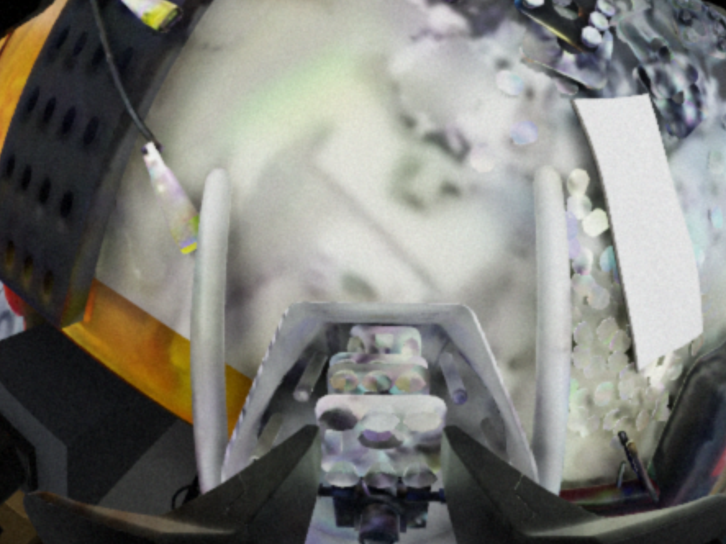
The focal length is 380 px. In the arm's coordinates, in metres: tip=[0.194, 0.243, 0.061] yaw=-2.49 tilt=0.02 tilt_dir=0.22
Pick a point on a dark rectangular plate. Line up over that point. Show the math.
Dark rectangular plate: pixel (530, 0)
Where the gripper would land: (380, 361)
Error right in the picture ≈ 0.069 m
Error up in the picture ≈ 0.169 m
Picture right, in the arm's axes = (cos(yaw), sin(yaw)) = (cos(-2.49), sin(-2.49)) = (-0.795, -0.606)
Picture up, in the arm's axes = (-sin(yaw), cos(yaw)) = (0.606, -0.795)
Move = error right × picture right + error up × picture up = 0.069 × (-0.795, -0.606) + 0.169 × (0.606, -0.795) = (0.048, -0.176) m
Goal = tip + move = (0.194, 0.243) + (0.048, -0.176) = (0.242, 0.067) m
Length of the move = √(0.048² + (-0.176)²) = 0.182 m
Lined up to begin with (within 0.02 m)? 0.182 ≥ 0.02, so no
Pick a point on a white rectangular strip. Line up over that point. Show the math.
White rectangular strip: pixel (662, 266)
Where the gripper would land: (380, 361)
Error right in the picture ≈ 0.142 m
Error up in the picture ≈ 0.046 m
Picture right, in the arm's axes = (cos(yaw), sin(yaw)) = (cos(-2.49), sin(-2.49)) = (-0.795, -0.606)
Picture up, in the arm's axes = (-sin(yaw), cos(yaw)) = (0.606, -0.795)
Move = error right × picture right + error up × picture up = 0.142 × (-0.795, -0.606) + 0.046 × (0.606, -0.795) = (-0.085, -0.123) m
Goal = tip + move = (0.194, 0.243) + (-0.085, -0.123) = (0.109, 0.120) m
Length of the move = √((-0.085)² + (-0.123)²) = 0.150 m
Lined up to begin with (within 0.02 m)? 0.150 ≥ 0.02, so no
